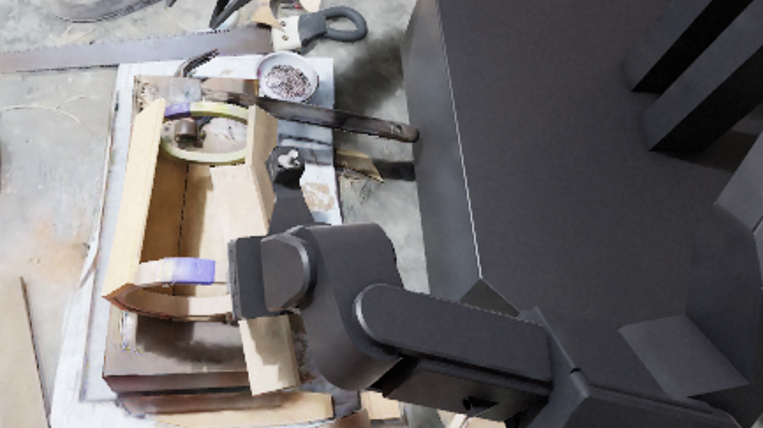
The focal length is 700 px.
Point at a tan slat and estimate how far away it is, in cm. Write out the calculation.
Location: (295, 411)
Endpoints: (144, 413), (332, 408)
Span in pixels = √((332 - 144)² + (413 - 408)²) = 188 px
Physical span ≈ 23.4 cm
Distance from the camera = focal length · physical span / span in pixels = 700 · 23.4 / 188 = 87.1 cm
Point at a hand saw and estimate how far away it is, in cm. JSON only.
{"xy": [29, 62], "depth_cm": 108.9}
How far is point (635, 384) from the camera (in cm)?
48.9
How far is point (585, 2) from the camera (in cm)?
104.9
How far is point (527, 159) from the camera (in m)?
0.886
